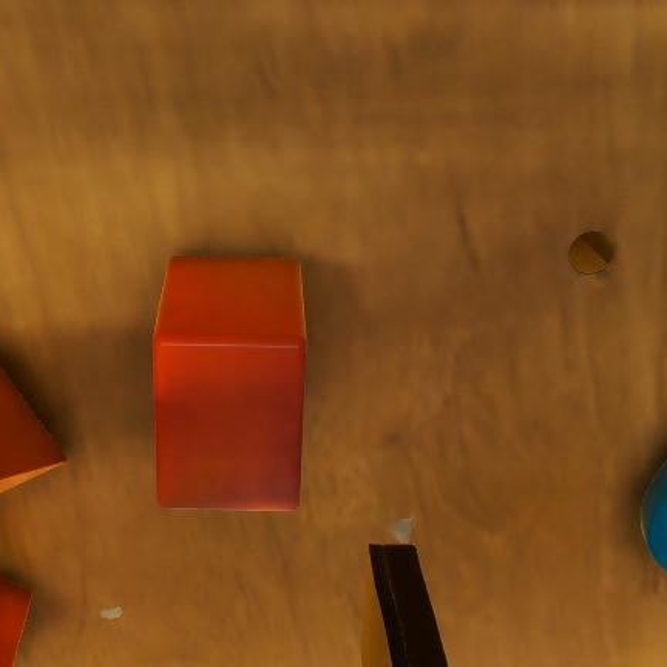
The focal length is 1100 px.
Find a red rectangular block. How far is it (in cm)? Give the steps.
Location: (235, 308)
Opposite edges: (230, 256), (230, 509)
Apparent size = 509 - 256 = 253 px
True size ≈ 5.0 cm
Depth = focal length · true size / apparent size = 1100 · 5.0 / 253 = 21.7 cm
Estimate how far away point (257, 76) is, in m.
0.208
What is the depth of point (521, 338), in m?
0.232
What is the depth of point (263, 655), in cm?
27.2
